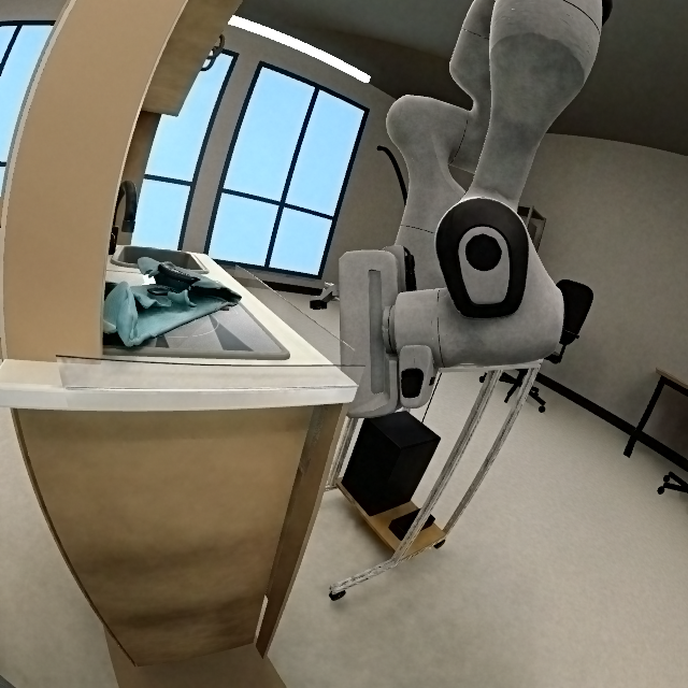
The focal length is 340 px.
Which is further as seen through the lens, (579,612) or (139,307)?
(579,612)

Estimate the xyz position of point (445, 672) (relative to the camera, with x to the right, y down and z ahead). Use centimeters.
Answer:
(23.9, 77.1, 49.0)

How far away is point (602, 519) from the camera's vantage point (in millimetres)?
1135

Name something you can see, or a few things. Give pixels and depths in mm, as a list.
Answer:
- light blue cloth (172, 296): 302 mm

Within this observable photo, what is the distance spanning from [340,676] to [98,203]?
0.86 metres

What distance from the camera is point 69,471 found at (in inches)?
7.68

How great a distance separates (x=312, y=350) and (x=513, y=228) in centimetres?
21.9

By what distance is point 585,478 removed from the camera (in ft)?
4.89

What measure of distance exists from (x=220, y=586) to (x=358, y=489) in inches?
24.34

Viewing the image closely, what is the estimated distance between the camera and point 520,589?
75.7 cm

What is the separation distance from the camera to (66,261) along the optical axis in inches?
5.86

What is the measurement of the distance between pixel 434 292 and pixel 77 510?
0.41 m

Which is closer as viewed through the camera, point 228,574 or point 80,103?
point 80,103

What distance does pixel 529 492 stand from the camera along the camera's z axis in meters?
1.29

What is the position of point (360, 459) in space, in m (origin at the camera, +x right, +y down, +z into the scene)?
(0.048, 0.333, 0.927)

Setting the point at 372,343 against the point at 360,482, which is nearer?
the point at 372,343

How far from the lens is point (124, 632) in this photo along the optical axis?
291 mm

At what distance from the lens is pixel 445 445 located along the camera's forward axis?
1565mm
